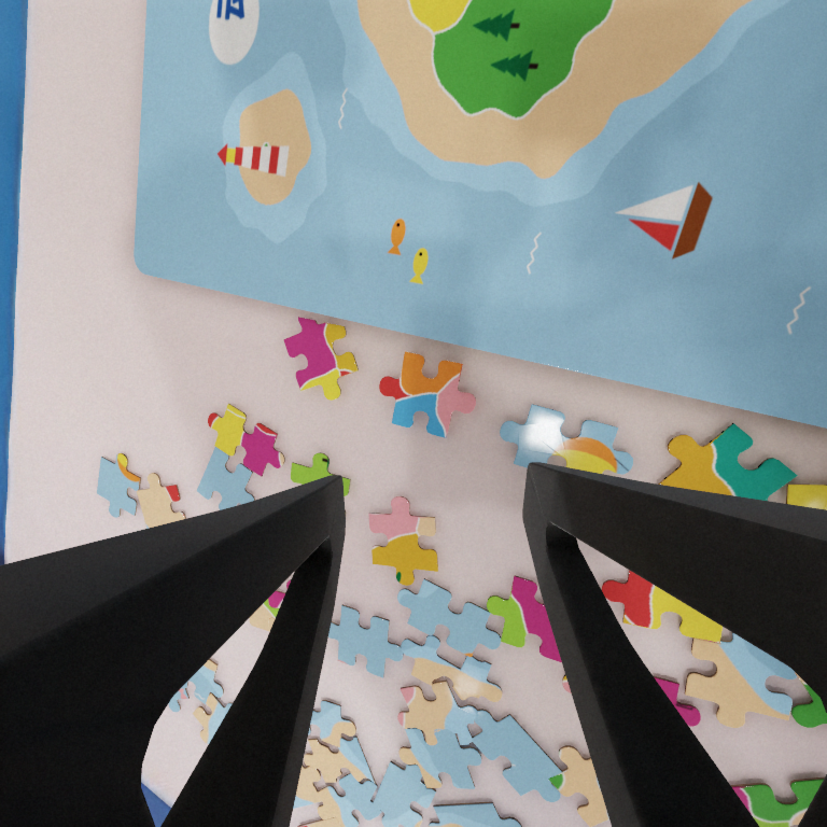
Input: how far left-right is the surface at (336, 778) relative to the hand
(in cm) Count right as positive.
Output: -4.1
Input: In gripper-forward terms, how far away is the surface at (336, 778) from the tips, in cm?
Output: 3.9
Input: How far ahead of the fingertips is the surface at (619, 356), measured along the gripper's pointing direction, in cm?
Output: 4.0
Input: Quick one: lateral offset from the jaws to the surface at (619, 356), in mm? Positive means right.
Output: 57
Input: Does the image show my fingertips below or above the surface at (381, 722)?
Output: above
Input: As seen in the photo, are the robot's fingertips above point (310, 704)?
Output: yes
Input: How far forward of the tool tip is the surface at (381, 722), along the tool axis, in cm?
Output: 4.0
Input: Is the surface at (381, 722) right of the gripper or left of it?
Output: left
